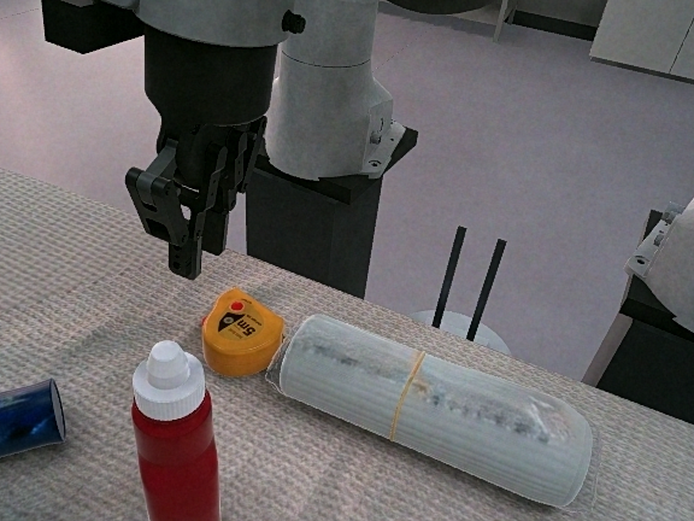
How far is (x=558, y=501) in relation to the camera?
1.327 ft

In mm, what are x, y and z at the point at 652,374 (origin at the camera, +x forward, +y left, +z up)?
(621, -328, -122)

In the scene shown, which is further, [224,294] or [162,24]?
[224,294]

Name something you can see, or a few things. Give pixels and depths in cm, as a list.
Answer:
- red bottle [170,452]: 31.4 cm
- yellow tape measure [248,349]: 47.5 cm

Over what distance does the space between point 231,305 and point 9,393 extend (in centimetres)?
17.8

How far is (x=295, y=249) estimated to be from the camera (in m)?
0.801

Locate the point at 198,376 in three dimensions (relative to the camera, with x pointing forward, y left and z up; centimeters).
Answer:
(30.7, 7.9, -6.2)

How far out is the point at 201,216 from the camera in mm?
381

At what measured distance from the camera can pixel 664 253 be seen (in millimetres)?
597

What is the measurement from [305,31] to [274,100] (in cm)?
12.0

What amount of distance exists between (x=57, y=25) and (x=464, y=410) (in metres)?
0.350

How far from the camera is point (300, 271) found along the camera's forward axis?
0.821 metres

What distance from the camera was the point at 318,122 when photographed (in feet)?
2.274

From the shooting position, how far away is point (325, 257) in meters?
0.780

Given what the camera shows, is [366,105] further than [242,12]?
Yes

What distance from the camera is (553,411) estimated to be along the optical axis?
41.4cm

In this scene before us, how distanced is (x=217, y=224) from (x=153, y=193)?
0.342ft

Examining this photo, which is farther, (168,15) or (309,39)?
(309,39)
